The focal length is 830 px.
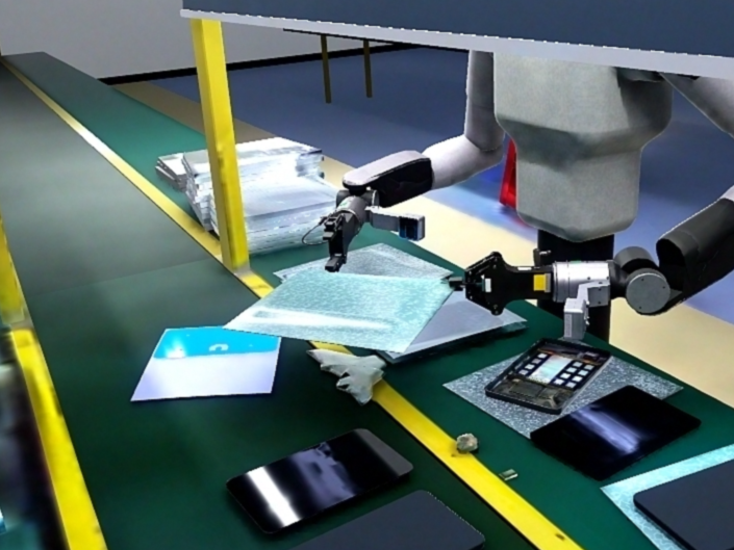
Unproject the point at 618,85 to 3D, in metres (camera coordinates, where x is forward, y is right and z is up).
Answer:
(1.219, 0.371, 0.279)

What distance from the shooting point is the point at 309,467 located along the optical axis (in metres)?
1.001

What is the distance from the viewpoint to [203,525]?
933 millimetres

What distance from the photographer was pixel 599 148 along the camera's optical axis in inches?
49.58

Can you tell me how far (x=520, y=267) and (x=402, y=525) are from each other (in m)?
0.447

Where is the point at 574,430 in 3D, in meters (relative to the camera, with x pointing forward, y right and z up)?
(1.040, 0.260, -0.196)

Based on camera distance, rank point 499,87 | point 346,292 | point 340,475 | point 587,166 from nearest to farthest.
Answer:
point 340,475 → point 346,292 → point 587,166 → point 499,87

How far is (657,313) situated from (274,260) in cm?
84.0

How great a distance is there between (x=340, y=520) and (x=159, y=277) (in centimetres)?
91.0

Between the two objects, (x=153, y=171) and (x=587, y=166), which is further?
(x=153, y=171)

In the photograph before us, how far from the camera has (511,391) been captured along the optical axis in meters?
1.142

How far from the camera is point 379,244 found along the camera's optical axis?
176.9 centimetres

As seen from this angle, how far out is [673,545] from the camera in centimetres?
84.3

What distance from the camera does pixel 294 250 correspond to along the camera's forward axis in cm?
179.2

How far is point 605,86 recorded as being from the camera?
1.209m

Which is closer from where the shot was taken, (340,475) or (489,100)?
(340,475)

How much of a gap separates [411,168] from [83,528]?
0.933 metres
